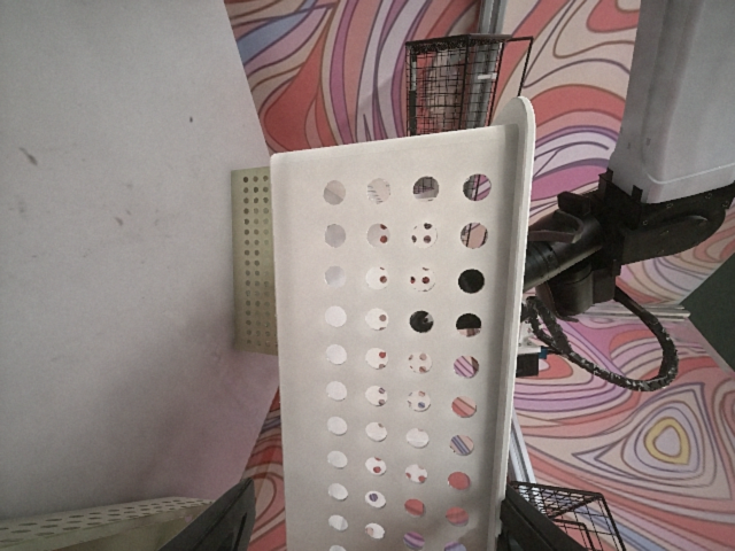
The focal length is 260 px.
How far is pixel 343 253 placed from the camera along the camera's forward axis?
91 millimetres

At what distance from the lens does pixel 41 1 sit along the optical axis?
0.177 metres

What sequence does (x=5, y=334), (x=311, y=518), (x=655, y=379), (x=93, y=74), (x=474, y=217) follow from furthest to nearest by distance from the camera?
1. (x=655, y=379)
2. (x=93, y=74)
3. (x=5, y=334)
4. (x=311, y=518)
5. (x=474, y=217)

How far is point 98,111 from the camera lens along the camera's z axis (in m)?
0.210

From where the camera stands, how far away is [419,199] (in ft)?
0.709

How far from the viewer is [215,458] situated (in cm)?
35.4

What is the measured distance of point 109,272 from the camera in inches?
8.73

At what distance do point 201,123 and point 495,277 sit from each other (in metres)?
0.387

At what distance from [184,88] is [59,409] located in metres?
0.327

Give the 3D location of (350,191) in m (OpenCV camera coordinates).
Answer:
(-0.006, -0.029, 0.087)

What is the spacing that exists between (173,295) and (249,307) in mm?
104

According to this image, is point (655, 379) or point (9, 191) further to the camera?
point (655, 379)

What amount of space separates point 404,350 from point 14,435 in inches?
10.65

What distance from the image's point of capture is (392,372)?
93 millimetres

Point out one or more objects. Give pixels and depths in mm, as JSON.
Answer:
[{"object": "black wire basket", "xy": [594, 496], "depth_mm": 261}, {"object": "white basket", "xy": [332, 348], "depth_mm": 174}]

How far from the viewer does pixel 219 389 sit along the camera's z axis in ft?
1.179

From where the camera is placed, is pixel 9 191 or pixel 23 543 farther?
pixel 9 191

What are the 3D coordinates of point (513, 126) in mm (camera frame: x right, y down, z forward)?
(44, -44, 77)
